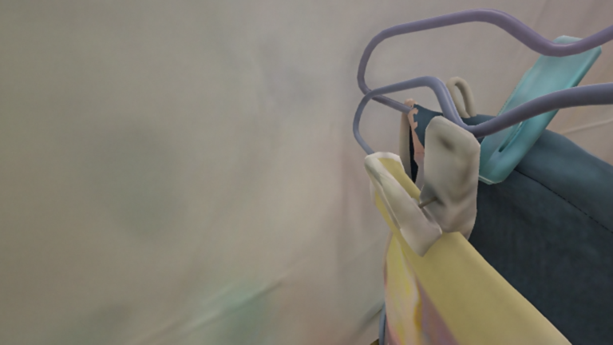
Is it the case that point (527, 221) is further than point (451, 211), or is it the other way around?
point (527, 221)

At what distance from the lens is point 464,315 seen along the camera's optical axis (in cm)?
6.4

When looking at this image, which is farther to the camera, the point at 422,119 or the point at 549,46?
the point at 422,119

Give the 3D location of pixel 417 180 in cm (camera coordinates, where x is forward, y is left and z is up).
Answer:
(11.8, -6.0, -0.4)

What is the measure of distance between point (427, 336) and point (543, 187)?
7.5cm

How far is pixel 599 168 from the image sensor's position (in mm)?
75

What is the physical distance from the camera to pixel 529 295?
0.10 meters

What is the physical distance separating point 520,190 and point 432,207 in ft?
0.16

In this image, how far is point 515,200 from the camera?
94mm

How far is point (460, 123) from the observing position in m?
0.06

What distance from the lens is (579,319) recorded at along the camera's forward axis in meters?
0.09

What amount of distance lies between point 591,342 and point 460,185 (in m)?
0.12

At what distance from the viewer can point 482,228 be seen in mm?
110

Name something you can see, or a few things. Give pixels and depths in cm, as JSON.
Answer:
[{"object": "light grey clothespin", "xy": [437, 204], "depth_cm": 6.9}]

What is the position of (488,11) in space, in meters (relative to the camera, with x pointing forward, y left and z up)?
(0.074, -0.061, 0.054)

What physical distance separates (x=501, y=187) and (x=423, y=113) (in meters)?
0.05

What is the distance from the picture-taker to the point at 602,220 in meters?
0.08
